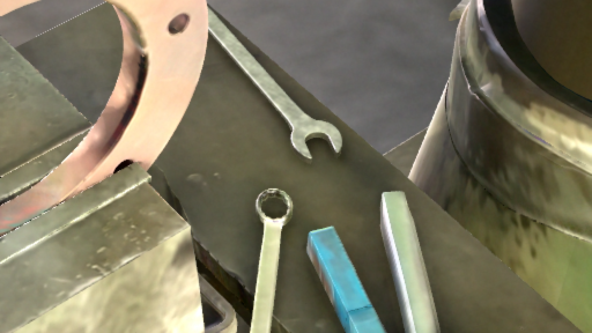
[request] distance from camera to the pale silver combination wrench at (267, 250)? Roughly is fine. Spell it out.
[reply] One hundred twelve centimetres.
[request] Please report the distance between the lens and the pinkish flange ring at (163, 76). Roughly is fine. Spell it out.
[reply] Ninety-four centimetres.
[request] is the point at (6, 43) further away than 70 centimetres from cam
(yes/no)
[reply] Yes.
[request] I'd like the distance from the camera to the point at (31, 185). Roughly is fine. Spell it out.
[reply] Ninety-six centimetres.
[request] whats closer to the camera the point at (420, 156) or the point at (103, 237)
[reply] The point at (103, 237).
